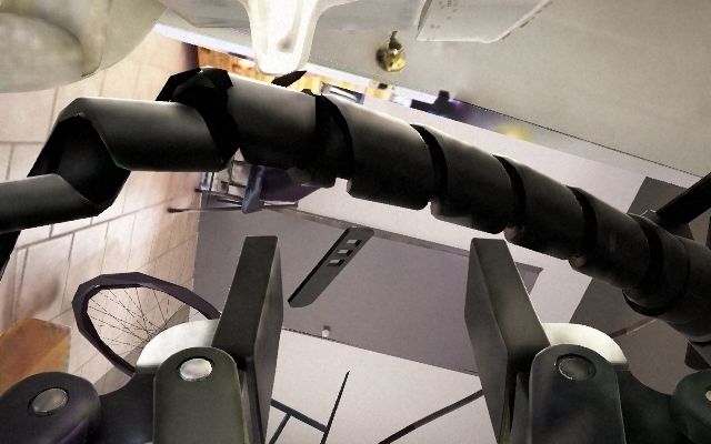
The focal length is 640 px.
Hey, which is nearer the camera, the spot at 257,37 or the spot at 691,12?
The spot at 257,37.
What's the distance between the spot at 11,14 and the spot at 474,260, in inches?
Roughly 6.0 inches.
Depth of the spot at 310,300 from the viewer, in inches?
Roughly 5.4 inches.
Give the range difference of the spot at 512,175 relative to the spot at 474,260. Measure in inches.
Roughly -1.8 inches.
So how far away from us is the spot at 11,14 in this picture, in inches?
Roughly 7.3 inches.
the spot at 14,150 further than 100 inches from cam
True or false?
False.
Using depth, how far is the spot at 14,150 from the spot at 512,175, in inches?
Roughly 72.2 inches.
